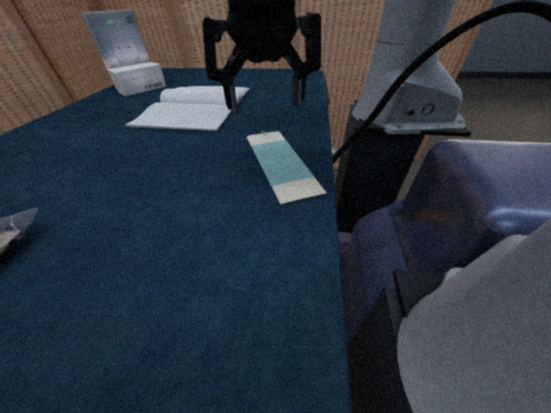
Of the tall white box near (113, 40) and the spot at pixel (318, 139), the camera is farther from the tall white box near (113, 40).
Comparing the white small box near (153, 79) and the green cream strip near (288, 187), the more distant object is the white small box.
The z-distance from the camera to the spot at pixel (221, 299) is 211 millimeters.
Of the open notebook near (195, 115) and the spot at pixel (126, 48), the lower depth value goes to the open notebook near (195, 115).
Looking through the camera, the spot at pixel (278, 119) is about 516 millimeters away.
